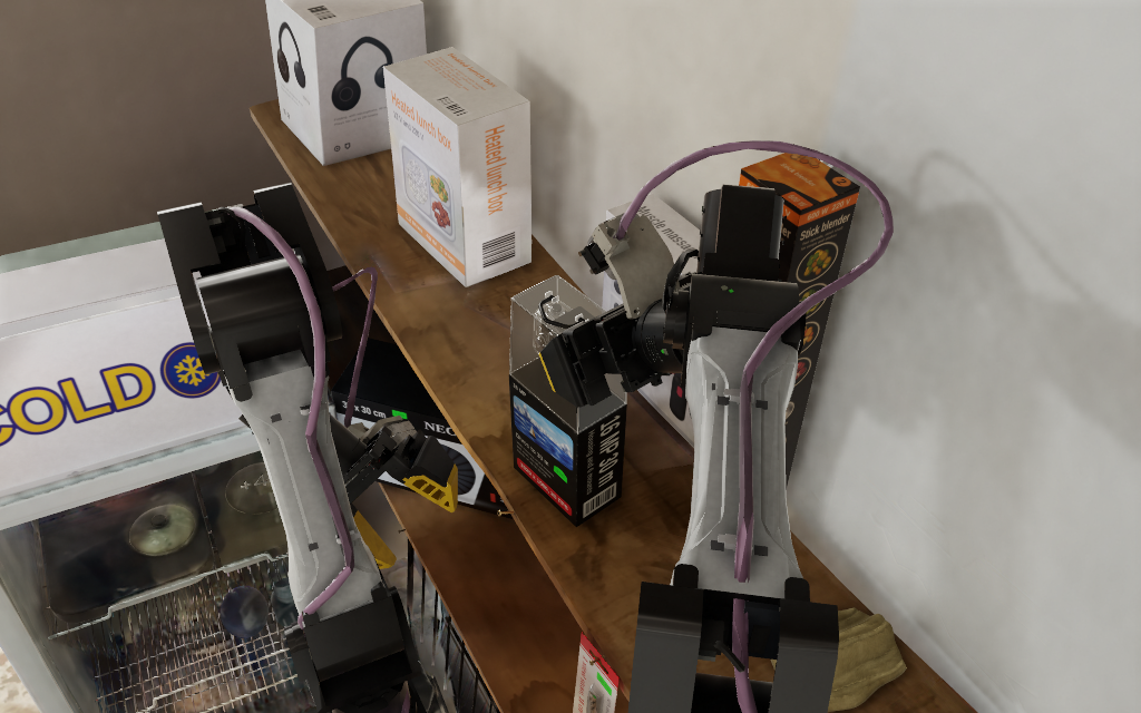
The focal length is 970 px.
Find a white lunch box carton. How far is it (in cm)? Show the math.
Position in the image: (458, 154)
Edges: (452, 46), (476, 283)
Span in pixels = sqrt((476 - 452)**2 + (283 - 46)**2) = 238 px
True span ~ 29.6 cm
Distance = focal length * true span / span in pixels = 970 * 29.6 / 238 = 120.6 cm
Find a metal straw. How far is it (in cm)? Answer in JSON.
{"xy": [600, 699], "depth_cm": 88.8}
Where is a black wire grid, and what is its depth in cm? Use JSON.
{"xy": [490, 711], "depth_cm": 228.4}
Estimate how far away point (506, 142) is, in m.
1.139
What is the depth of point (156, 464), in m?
1.294
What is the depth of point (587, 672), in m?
0.899
